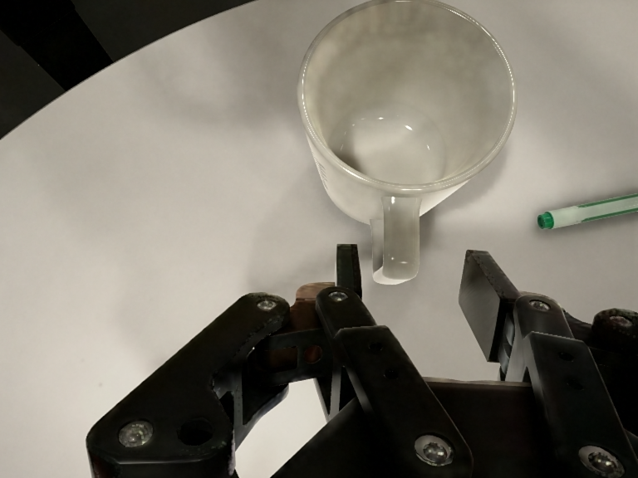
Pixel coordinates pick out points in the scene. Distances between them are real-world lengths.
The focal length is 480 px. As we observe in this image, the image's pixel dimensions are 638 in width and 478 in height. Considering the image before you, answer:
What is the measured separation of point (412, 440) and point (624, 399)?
0.084 m

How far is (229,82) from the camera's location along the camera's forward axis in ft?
1.003

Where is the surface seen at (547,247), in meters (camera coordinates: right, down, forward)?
(0.133, 0.005, 0.278)

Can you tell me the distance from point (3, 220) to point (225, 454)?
10.80 inches

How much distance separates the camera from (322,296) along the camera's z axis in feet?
0.405

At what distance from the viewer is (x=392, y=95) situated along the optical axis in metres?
0.273

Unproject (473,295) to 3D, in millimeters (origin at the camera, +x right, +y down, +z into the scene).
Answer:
(51, 18, 156)

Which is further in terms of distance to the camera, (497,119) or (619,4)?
(619,4)

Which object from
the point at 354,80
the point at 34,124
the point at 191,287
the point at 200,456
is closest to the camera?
the point at 200,456

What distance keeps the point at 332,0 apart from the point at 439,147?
0.428 feet

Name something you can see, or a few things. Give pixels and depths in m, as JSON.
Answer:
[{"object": "white cup", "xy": [371, 131], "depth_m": 0.286}]

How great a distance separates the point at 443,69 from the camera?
0.781 feet

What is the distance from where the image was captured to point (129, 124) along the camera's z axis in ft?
0.982

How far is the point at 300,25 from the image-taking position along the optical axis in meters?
0.316

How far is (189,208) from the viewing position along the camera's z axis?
285 millimetres

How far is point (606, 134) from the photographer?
0.966 feet

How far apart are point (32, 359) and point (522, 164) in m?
0.306

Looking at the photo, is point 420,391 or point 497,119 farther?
point 497,119
